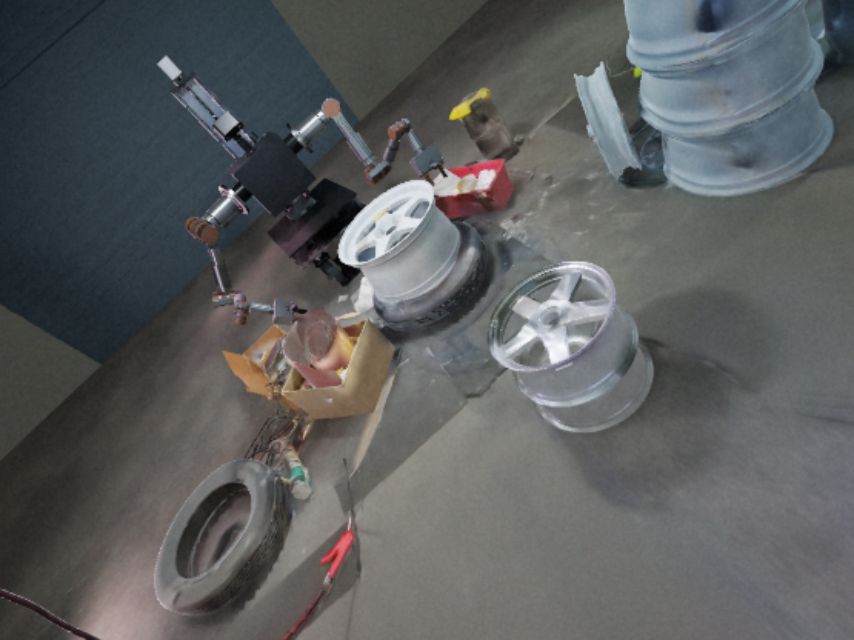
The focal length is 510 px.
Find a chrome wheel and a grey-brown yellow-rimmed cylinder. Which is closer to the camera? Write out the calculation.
Chrome wheel: pixel (587, 296), depth ≈ 153.9 cm
Grey-brown yellow-rimmed cylinder: pixel (479, 114), depth ≈ 253.0 cm
Comparison: 153.9 < 253.0
Closer: chrome wheel
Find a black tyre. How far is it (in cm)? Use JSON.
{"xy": [199, 597], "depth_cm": 175.3}
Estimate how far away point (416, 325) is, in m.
2.152
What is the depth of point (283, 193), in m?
2.500
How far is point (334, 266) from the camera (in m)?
2.707
